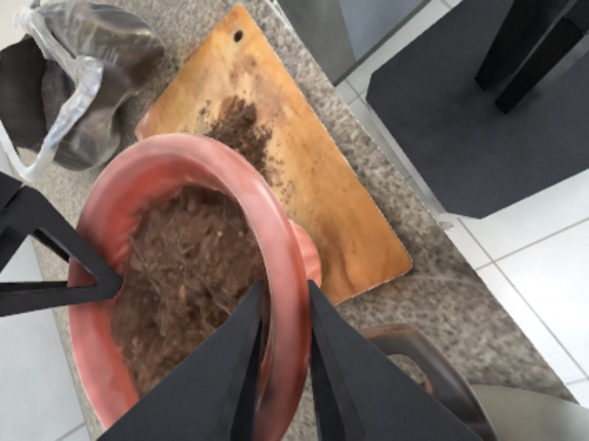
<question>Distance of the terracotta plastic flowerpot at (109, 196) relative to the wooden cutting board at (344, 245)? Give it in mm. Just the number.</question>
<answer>181</answer>
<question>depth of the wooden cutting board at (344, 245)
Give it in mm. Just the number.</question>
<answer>224</answer>
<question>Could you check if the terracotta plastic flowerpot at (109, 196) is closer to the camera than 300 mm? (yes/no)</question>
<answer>yes</answer>
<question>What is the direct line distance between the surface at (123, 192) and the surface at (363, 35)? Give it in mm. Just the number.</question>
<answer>1111</answer>
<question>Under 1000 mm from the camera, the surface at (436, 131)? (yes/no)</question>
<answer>yes</answer>
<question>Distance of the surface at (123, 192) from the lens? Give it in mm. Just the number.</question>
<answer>147</answer>
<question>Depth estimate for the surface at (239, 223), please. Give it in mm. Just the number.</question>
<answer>118</answer>
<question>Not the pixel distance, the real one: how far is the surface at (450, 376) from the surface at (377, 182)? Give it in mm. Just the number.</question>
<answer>146</answer>
